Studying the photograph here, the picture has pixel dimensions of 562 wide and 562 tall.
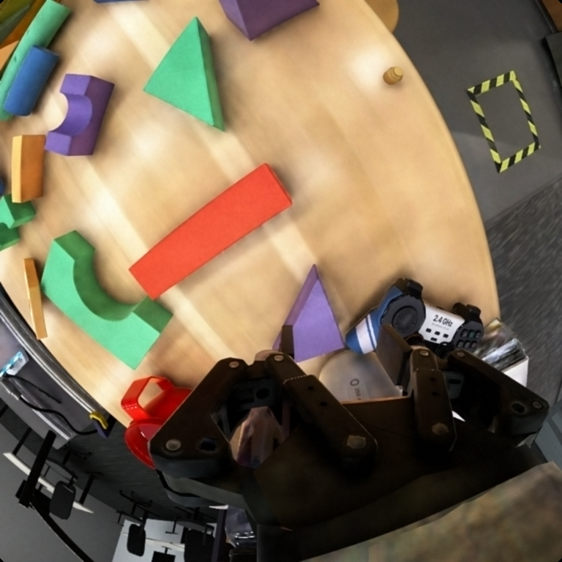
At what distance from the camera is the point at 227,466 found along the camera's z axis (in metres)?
0.062

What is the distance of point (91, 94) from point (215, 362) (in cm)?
30.9

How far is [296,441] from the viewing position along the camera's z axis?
68mm

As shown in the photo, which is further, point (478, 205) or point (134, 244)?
point (478, 205)

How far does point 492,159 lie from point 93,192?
1700 millimetres

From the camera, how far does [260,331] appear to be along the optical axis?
281 millimetres

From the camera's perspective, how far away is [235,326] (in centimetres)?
28.0

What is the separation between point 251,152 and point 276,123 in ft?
0.108

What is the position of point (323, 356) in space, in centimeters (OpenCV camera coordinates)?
(4.7, 8.4, 29.4)

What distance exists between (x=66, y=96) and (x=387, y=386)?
0.406 metres

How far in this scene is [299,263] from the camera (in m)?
0.250

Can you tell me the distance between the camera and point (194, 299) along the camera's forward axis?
10.56 inches

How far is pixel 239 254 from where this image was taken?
0.813 feet

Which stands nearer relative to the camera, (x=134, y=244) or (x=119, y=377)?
(x=134, y=244)

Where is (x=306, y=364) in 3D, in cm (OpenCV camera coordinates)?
(2.9, 9.5, 29.9)

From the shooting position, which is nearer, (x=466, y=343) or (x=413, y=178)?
(x=413, y=178)

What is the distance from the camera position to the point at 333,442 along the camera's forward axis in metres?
0.061

